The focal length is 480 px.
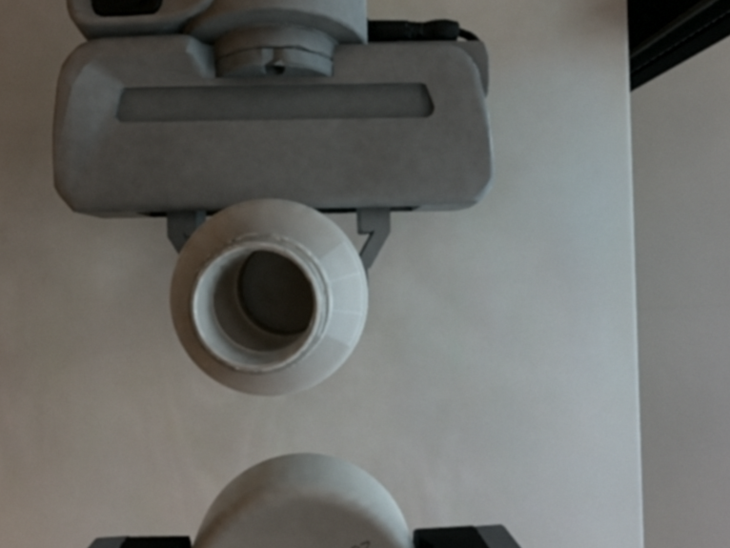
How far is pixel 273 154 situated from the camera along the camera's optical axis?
0.21m

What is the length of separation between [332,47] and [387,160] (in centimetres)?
5.7

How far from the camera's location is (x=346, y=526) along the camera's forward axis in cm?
7.2

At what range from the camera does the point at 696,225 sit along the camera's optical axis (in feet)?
3.66

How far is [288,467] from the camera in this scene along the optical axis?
77 mm

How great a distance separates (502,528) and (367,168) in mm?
165

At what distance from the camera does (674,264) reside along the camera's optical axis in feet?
3.64

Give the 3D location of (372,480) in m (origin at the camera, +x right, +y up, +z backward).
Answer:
(0.001, -0.036, -0.082)

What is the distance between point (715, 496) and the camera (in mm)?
1121

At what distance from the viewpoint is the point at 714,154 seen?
112.0cm

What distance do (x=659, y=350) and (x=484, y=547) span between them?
121.2 centimetres

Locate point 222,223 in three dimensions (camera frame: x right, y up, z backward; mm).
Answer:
(-46, 16, -150)

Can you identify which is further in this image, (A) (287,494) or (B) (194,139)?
(B) (194,139)

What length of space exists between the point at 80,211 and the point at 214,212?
61mm

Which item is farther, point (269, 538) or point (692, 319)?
point (692, 319)

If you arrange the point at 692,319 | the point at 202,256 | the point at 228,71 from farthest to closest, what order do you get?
the point at 692,319, the point at 228,71, the point at 202,256

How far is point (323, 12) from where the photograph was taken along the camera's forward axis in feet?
0.63
